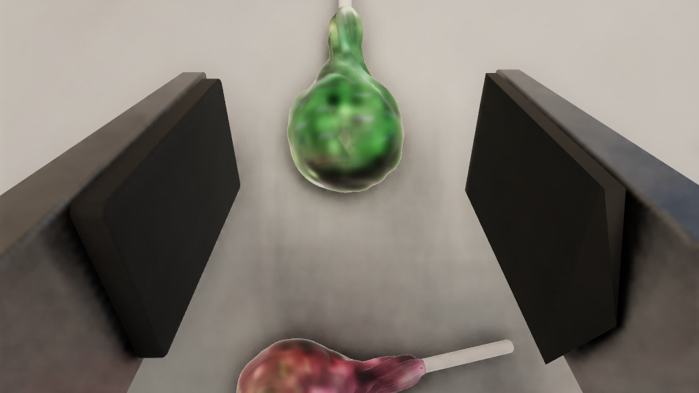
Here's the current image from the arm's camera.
**Relative to my fingertips, how far to the side is the green lollipop at [336, 140] (cm)?**
left: 0.3 centimetres

**My fingers vs the point at [244, 79]: how far apart, left to right (cm)?**
left: 3.1 centimetres

**Operator question: is the point at [396, 138] to the gripper's left in this view?**
no

**Looking at this photo, what's the depth of the green lollipop at [336, 140] (cm)?**
8.6 centimetres

